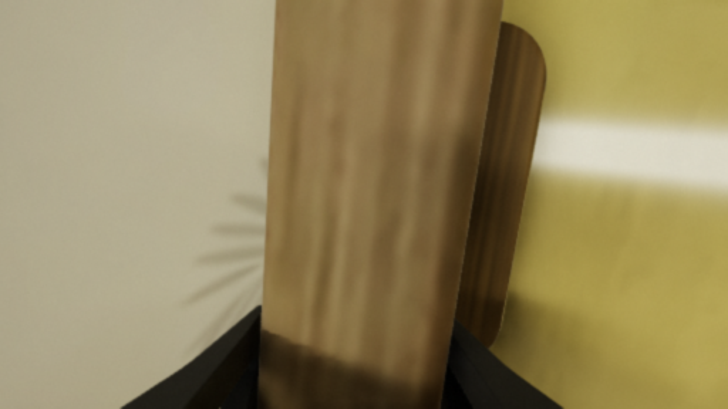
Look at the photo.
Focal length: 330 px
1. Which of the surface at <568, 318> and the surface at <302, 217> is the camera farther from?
surface at <568, 318>
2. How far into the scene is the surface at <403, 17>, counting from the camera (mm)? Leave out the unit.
68
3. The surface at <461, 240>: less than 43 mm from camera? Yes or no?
no
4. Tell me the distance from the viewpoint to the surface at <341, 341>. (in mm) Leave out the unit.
83
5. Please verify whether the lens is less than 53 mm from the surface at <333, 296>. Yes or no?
no
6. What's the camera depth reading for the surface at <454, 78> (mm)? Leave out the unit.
67
